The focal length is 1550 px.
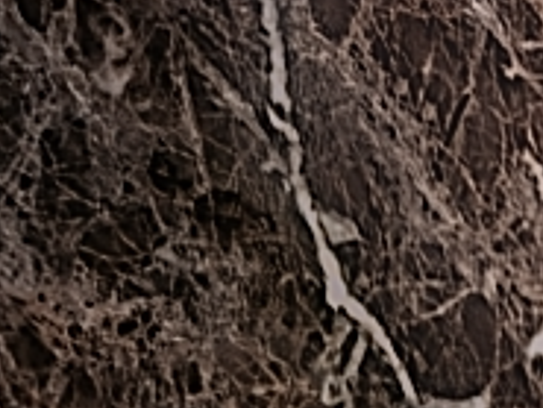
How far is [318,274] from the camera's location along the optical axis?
0.416 meters

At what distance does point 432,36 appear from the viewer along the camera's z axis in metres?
0.435

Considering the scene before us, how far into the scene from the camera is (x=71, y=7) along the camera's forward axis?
1.256 ft

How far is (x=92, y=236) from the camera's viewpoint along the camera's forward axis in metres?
0.385

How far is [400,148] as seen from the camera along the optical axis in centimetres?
42.9

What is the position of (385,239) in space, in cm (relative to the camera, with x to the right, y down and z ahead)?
(3.1, 0.9, 42.7)

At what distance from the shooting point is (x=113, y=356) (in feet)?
1.269

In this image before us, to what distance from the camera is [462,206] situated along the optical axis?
1.440 feet

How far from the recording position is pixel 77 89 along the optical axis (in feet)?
1.258

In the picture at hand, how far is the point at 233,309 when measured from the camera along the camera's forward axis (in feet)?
1.324
